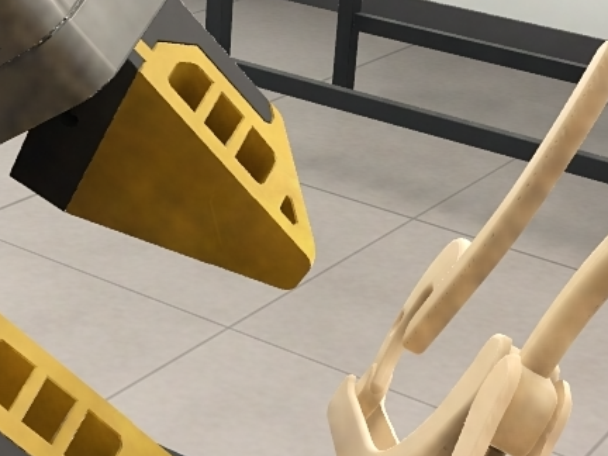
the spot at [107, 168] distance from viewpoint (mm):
333
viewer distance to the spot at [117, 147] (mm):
326
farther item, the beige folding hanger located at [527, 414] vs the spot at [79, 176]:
spot at [79, 176]
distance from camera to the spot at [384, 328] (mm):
2273
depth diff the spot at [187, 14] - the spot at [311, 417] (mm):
-1681
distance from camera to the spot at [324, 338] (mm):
2226
